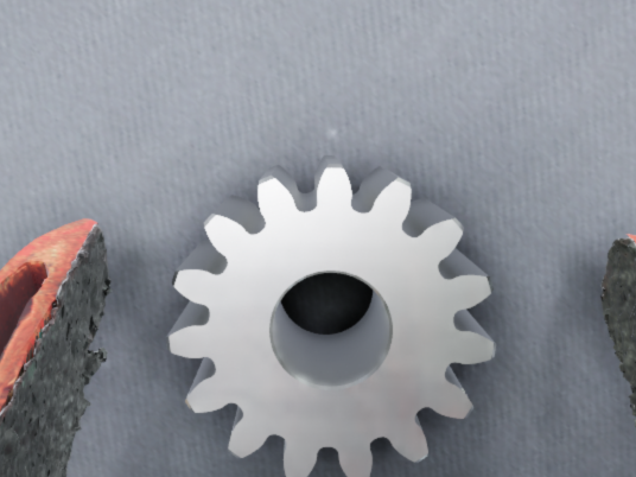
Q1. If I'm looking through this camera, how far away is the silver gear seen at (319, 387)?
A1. approx. 99 mm

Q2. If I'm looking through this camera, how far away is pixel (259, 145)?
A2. approx. 119 mm

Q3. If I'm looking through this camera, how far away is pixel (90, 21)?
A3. approx. 116 mm

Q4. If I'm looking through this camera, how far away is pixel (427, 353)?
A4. approx. 98 mm

